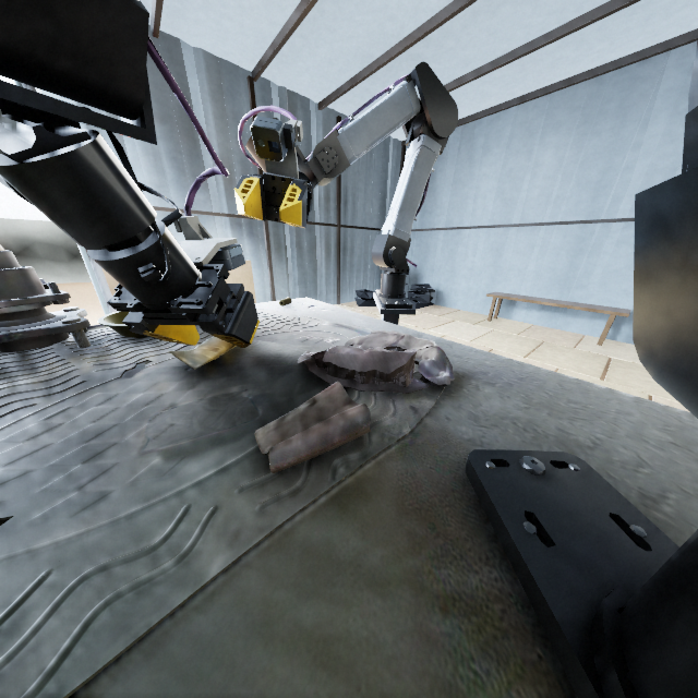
> Between the spot at pixel [168, 485] and the crumpled greyish scrap at [356, 361], what's the distance?
15.7 cm
> Distance from the spot at pixel [17, 473] to the spot at pixel [12, 47]?
21.7 cm
> Between the spot at pixel [164, 609] and the crumpled greyish scrap at [356, 361], which is at greater depth?
the crumpled greyish scrap at [356, 361]
> I need to know if the spot at pixel [87, 396] is closer than 40 cm to the camera.
yes
> Length of the straight line joining the spot at pixel [87, 396] and the spot at pixel [24, 369]?
12.2 cm
> the depth at the spot at pixel [168, 485]?
13.4 cm
> How far away from the viewer does the spot at pixel [13, 594] sit?
9.1 cm
> Is it more than 9.4 cm from the camera to the spot at pixel [17, 473]?
yes
